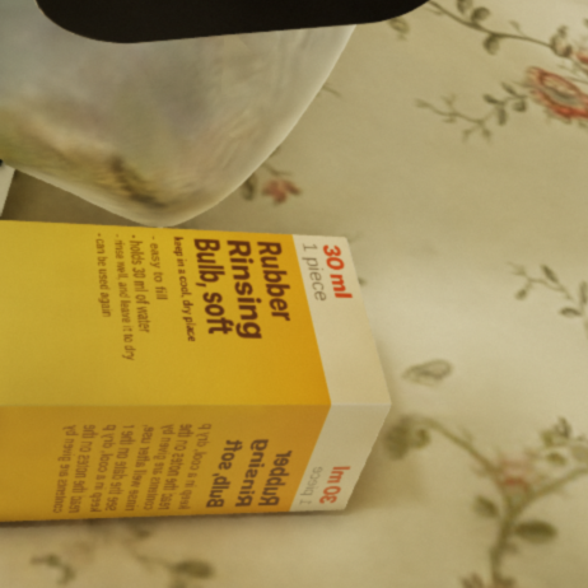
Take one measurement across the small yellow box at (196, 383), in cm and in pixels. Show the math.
Real size ≈ 6.0 cm
Edges: (196, 230), (196, 513)
Size in pixels = 513 − 230 = 283 px
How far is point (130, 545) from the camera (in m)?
0.250
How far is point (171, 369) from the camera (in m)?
0.235
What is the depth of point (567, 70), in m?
0.414
